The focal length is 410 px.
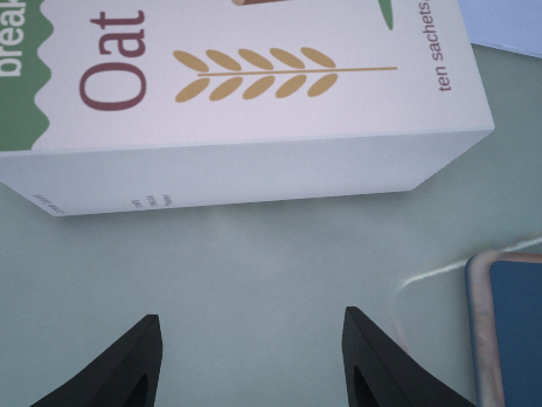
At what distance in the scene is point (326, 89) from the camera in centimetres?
13.9

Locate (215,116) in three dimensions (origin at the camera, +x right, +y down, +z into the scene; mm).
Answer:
(-18, -28, 131)

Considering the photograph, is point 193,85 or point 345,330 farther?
point 193,85

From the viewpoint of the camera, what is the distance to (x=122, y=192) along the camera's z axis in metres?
0.160

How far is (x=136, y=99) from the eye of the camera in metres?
0.129

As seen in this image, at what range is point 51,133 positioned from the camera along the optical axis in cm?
12.3

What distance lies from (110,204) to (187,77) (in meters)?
0.070

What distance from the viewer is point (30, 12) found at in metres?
0.134

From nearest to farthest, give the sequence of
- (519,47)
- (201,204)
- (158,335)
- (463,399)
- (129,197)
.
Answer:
(463,399) → (158,335) → (129,197) → (201,204) → (519,47)

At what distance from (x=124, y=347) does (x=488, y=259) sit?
16.6 cm

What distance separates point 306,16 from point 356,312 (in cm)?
10.5

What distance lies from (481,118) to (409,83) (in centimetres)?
2.8

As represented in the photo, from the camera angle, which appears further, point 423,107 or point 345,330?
point 423,107

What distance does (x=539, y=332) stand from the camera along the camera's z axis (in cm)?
18.1

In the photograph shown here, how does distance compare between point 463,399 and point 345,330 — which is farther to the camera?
point 345,330

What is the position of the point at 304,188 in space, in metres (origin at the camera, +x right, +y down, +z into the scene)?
(0.015, -0.007, 0.182)

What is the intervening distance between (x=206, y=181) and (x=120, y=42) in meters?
0.057

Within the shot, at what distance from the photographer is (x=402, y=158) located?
158 millimetres

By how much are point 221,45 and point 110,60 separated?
0.037 m

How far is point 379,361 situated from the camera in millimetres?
80

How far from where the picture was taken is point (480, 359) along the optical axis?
177 millimetres

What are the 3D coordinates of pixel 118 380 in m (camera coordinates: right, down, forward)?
(-0.031, 0.036, 0.081)

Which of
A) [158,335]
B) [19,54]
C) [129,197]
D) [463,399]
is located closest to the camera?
[463,399]
